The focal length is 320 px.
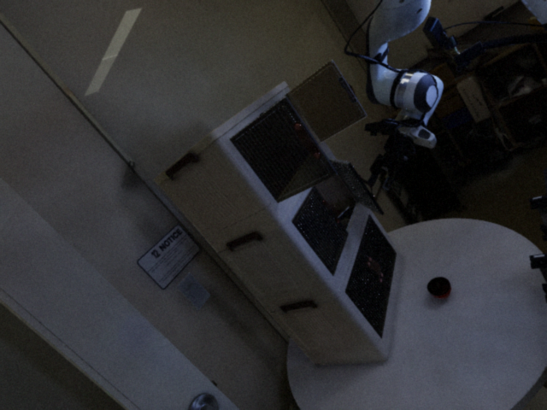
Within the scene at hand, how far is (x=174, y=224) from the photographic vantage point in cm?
114.7

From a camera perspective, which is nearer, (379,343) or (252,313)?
(379,343)

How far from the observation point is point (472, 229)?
116.3 cm

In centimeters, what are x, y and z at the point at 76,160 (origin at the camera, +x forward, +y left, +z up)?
(99.0, 61.2, 13.9)

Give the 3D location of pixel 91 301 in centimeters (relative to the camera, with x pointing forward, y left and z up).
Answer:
(76.7, 43.9, -23.3)

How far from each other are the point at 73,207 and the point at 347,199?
930mm

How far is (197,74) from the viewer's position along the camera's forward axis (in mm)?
1452

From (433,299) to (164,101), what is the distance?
1222 mm

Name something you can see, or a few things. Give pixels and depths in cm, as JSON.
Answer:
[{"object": "cabinet tier", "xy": [292, 143], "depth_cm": 71.9}, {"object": "dark pot lid", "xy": [436, 283], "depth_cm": 100.9}, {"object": "white storage cabinet", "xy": [367, 335], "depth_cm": 92.1}]

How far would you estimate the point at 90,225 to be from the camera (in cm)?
95.8

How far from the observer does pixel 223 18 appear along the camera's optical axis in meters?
1.71

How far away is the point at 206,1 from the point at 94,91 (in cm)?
91.7

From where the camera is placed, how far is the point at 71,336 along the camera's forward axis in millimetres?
721

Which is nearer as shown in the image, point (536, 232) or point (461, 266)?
point (461, 266)

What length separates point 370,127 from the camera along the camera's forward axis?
934mm

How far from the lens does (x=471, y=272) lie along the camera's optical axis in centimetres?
101.0

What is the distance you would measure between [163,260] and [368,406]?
755 mm

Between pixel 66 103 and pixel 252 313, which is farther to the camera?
pixel 252 313
